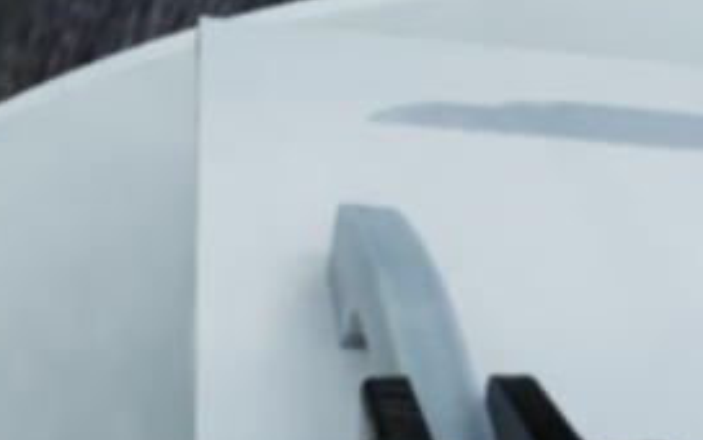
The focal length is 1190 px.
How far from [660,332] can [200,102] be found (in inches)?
5.16

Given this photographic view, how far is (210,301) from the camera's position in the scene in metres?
0.232

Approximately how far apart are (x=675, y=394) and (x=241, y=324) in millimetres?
84

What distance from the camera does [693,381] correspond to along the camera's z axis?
235 millimetres

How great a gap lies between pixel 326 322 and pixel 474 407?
6.7 centimetres

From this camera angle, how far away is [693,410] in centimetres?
22.7

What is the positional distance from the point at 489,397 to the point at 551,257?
10.4 cm

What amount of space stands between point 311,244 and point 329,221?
0.038 feet

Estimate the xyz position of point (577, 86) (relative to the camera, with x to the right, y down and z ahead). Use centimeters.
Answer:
(6.7, -3.9, 35.8)

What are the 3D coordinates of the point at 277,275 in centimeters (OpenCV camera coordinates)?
(-1.5, 1.1, 24.4)

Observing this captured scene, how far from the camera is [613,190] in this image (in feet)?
0.990

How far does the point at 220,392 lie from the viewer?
0.684 feet

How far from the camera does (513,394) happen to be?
16.0 centimetres

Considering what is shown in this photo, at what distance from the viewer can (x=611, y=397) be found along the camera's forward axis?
0.741ft

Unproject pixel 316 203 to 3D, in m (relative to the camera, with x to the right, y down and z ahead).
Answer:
(-0.008, -0.004, 0.272)

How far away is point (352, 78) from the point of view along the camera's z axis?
337mm

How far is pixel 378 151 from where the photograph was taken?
300 millimetres
